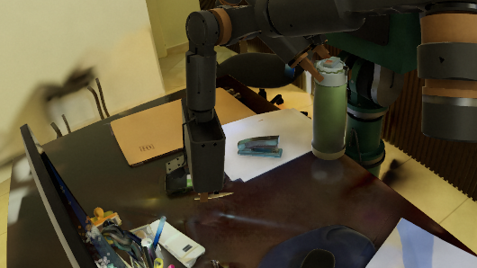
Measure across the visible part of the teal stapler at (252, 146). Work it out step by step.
True size: about 10.4 cm
Opposite edges: (237, 146), (277, 146)
Apparent size = 277 - 237 = 40 px
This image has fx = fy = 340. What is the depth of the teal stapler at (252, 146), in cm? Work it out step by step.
Depth = focal length * true size / apparent size = 340 * 10.4 / 40 = 88.4 cm
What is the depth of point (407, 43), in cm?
58.5
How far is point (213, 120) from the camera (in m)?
0.487
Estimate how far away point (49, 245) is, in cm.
68.4
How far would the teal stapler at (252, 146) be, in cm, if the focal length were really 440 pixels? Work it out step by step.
Depth = focal length * true size / apparent size = 440 * 10.4 / 40 = 114.4 cm
